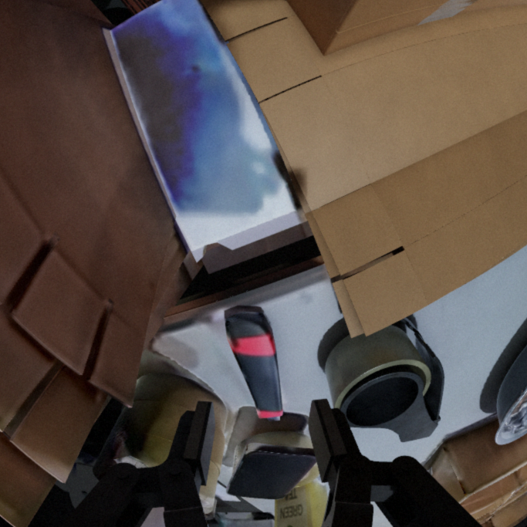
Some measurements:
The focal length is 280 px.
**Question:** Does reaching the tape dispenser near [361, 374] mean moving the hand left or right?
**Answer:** Right, I think.

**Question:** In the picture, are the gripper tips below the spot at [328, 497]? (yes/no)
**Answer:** No.

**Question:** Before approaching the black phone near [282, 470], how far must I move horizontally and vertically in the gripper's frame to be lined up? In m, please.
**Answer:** The alignment correction needed for the black phone near [282, 470] in the end effector's frame is 0.030 metres to the right and 0.197 metres down.

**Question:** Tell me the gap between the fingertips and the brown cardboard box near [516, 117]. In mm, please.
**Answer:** About 356 millimetres straight-line.

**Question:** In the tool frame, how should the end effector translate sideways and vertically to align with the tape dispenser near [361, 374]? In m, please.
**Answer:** The alignment correction needed for the tape dispenser near [361, 374] in the gripper's own frame is 0.079 metres to the right and 0.030 metres down.

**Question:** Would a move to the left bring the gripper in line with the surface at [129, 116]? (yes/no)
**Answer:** Yes

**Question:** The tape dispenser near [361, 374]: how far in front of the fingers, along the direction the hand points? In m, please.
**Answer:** Approximately 0.066 metres.

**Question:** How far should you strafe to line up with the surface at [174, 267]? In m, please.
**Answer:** Close to 0.080 metres to the left.

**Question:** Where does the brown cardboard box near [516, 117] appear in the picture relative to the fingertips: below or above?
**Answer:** In the picture, the brown cardboard box near [516, 117] is above the fingertips.

